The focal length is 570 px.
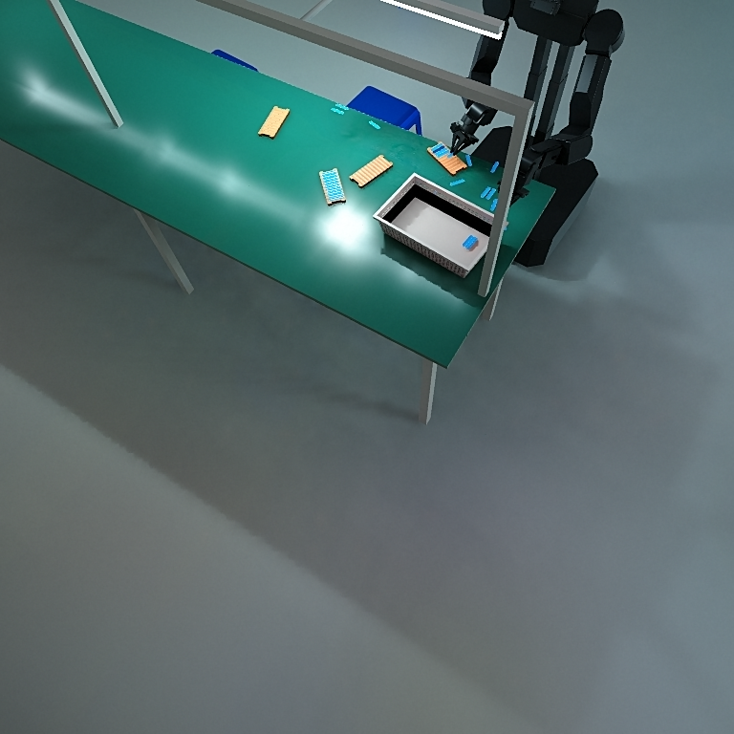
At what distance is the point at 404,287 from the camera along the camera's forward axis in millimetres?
2069

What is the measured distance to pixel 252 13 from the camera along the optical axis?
5.102 ft

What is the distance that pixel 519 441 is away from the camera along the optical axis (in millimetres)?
2529

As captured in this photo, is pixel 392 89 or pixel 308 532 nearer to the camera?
pixel 308 532

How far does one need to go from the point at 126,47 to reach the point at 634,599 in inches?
131.95

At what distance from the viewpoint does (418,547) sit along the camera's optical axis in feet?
7.718

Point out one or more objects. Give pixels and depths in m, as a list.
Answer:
- perforated basket [423,214]: 2.209 m
- tan grooved board [269,129]: 2.450 m

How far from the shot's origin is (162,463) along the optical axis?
8.445 ft

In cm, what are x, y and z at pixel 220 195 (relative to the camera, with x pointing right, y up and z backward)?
(-59.5, 69.6, -231.4)

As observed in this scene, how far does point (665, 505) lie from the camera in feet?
7.787

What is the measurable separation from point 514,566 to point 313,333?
140.1 centimetres

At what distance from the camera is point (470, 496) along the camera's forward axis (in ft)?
7.982

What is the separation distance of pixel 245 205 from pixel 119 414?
1178mm

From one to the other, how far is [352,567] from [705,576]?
1396mm

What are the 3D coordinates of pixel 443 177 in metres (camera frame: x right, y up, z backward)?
(0.309, 0.762, -2.292)

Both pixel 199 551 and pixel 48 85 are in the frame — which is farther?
pixel 48 85

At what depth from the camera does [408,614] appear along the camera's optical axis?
2.242m

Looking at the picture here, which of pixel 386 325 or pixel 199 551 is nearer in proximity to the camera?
pixel 386 325
